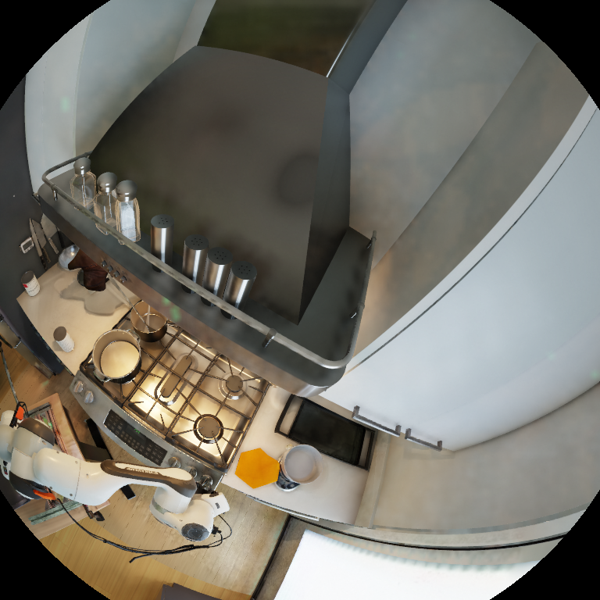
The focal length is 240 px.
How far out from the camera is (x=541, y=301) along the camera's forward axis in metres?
0.26

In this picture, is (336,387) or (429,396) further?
(336,387)

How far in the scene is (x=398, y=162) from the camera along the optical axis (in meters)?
0.49

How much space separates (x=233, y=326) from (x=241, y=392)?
0.86 meters

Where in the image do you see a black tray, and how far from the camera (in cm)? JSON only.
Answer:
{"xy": [319, 433], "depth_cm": 103.6}

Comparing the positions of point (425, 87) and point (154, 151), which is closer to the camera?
point (154, 151)

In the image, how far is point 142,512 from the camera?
3.193 ft

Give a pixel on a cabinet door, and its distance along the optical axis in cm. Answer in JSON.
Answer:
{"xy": [551, 305], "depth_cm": 24.9}

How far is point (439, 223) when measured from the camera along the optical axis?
1.326 ft

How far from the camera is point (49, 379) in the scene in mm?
1126

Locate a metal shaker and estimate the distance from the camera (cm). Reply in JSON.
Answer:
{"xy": [219, 278], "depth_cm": 27.8}

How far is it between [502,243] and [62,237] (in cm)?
176.3

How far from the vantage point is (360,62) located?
0.32 meters

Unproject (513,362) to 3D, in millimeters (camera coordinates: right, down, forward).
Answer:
(424, 123, 344)

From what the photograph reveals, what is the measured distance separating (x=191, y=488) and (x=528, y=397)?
879mm

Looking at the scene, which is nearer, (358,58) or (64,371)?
(358,58)

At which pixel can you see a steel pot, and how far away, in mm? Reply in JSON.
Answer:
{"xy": [122, 356], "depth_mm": 843}

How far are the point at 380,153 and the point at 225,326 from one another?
1.680ft

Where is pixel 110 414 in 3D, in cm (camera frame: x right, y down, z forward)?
(-76.8, 46.4, 70.6)

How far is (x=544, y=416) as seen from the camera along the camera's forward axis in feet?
1.30

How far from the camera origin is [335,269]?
48.4cm
